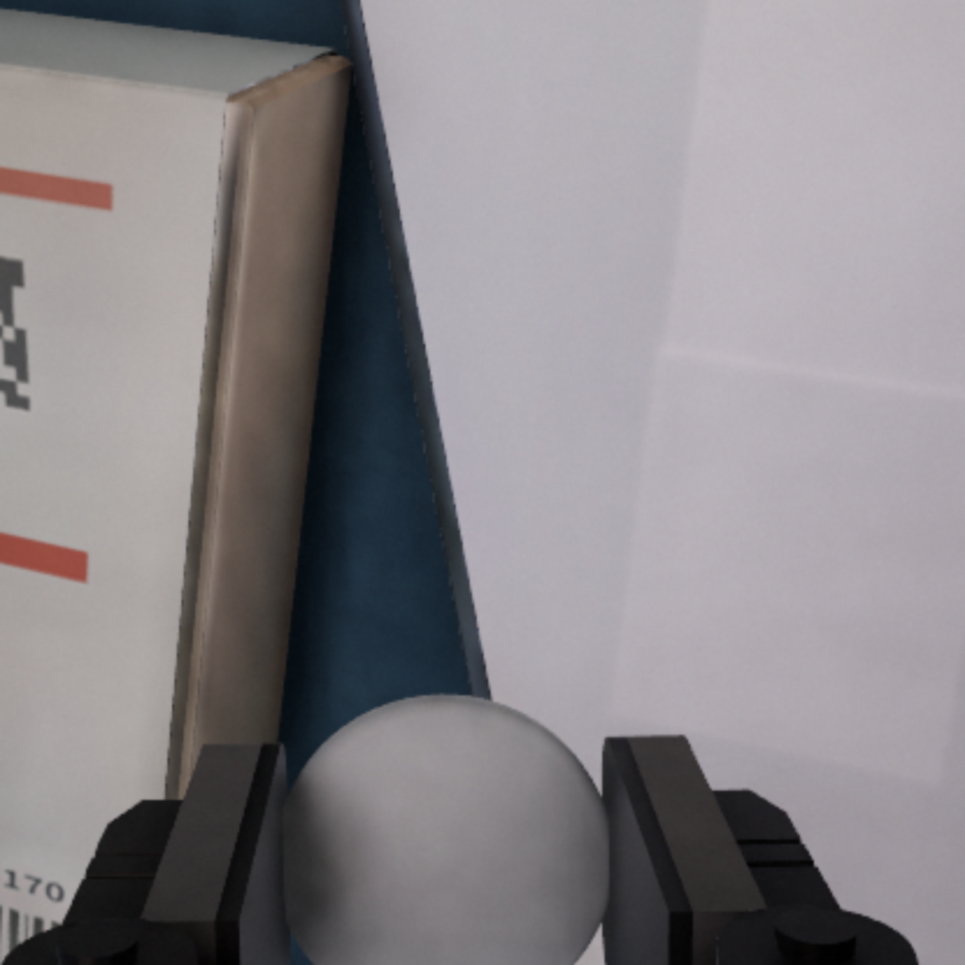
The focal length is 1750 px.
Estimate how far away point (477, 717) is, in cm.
14.7
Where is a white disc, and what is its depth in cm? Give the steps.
Pixel: (433, 824)
Edges: (284, 859), (609, 859)
Size in pixels = 609 - 284 = 325 px
True size: about 2.8 cm
Depth = focal length * true size / size in pixels = 1750 * 2.8 / 325 = 15.1 cm
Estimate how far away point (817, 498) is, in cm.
23.8
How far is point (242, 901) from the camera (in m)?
0.118
